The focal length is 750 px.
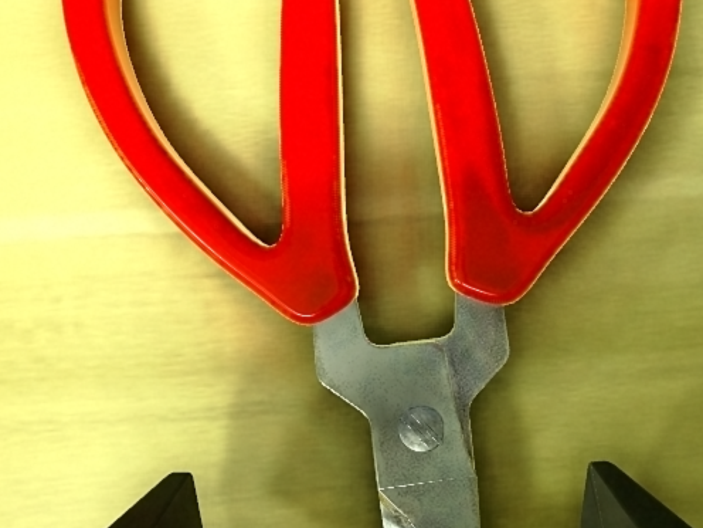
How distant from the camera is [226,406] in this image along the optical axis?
11.9 centimetres

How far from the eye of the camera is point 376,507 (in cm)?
11.7

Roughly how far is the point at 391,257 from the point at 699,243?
49 mm

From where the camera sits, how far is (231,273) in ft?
0.362

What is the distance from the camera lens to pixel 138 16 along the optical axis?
12.2cm

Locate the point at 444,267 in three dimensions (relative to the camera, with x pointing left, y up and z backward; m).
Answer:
(-0.015, -0.001, -0.118)

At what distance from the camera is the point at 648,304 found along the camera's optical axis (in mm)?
116

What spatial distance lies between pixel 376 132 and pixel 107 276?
48mm

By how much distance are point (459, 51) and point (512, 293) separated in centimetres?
3.6

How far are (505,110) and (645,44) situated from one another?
23 mm

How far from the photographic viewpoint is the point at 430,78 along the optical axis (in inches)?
4.33

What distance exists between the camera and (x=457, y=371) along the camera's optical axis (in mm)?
112

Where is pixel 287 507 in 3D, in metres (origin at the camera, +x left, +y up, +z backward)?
(0.010, -0.038, -0.118)

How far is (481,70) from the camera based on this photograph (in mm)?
109

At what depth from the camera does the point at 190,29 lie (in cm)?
12.1

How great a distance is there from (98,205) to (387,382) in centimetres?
5.4

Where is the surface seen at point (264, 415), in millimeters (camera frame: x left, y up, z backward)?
(14, -24, -119)

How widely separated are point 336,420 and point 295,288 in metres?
0.024
